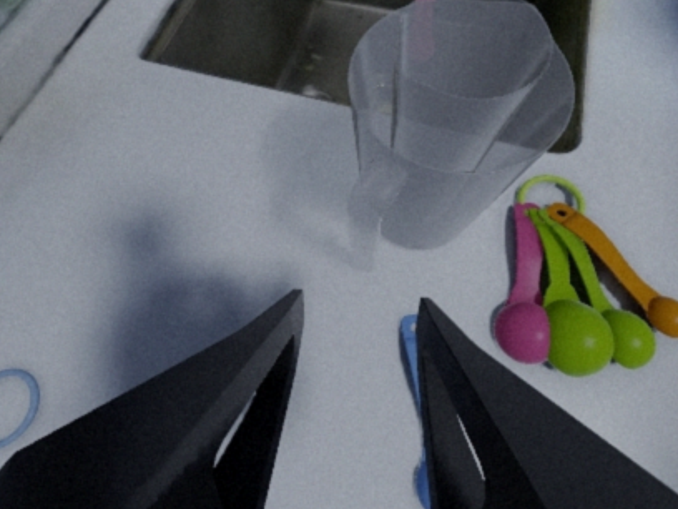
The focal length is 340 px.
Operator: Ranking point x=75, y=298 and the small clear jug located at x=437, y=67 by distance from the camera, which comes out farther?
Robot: point x=75, y=298
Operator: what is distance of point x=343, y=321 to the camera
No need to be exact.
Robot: 23cm
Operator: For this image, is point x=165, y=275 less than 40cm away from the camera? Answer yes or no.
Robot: yes
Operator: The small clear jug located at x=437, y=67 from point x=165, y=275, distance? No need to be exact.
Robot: 22cm
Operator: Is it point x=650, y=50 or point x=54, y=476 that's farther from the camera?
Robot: point x=650, y=50
